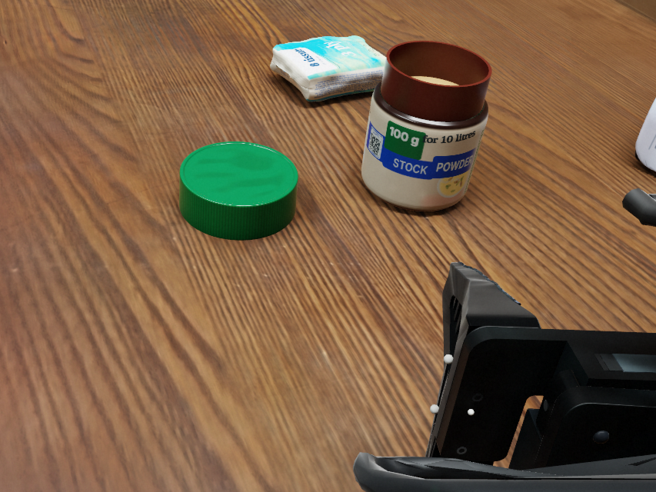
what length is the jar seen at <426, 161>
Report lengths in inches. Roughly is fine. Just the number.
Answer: 4
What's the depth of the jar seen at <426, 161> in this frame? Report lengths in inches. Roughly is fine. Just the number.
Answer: 17
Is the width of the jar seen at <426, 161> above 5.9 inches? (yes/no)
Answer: no
